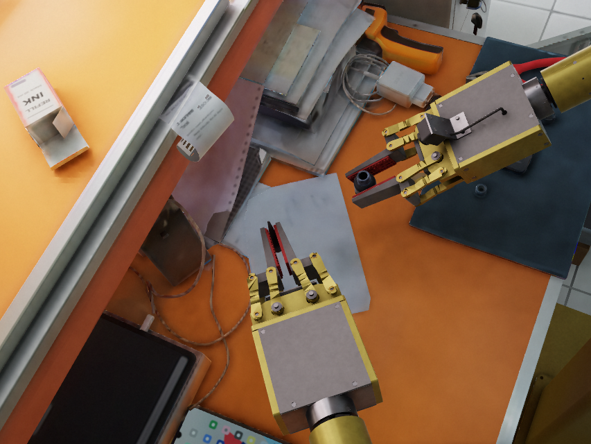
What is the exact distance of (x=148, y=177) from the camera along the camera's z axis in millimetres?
613

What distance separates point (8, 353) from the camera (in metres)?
0.53

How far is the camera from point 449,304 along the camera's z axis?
32.53 inches

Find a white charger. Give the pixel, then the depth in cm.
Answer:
(391,84), 94.9 cm

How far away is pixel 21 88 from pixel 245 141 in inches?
13.48

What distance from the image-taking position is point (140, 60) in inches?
26.20

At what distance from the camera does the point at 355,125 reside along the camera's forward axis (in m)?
0.96

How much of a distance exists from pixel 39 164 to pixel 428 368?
1.654 feet

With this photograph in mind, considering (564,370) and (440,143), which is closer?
(440,143)

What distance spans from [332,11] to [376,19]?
0.326ft

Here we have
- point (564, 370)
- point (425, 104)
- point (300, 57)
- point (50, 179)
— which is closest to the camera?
point (50, 179)

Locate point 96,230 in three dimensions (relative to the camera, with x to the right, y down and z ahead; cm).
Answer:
(-18.0, 0.8, 57.9)

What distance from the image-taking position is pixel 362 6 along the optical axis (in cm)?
102.3

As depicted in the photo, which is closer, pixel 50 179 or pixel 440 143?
pixel 50 179

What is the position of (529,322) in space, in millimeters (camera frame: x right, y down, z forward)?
(289, 123, 805)

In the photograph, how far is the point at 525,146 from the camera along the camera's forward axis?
25.95 inches

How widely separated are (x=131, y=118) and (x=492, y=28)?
1.76m

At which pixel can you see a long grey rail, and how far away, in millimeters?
(212, 11), 660 millimeters

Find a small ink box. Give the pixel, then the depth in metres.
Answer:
(45, 129), 0.620 metres

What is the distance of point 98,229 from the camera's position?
0.58 metres

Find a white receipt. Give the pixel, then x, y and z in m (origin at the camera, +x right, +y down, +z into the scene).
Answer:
[201,126], at (-0.092, -0.093, 0.630)
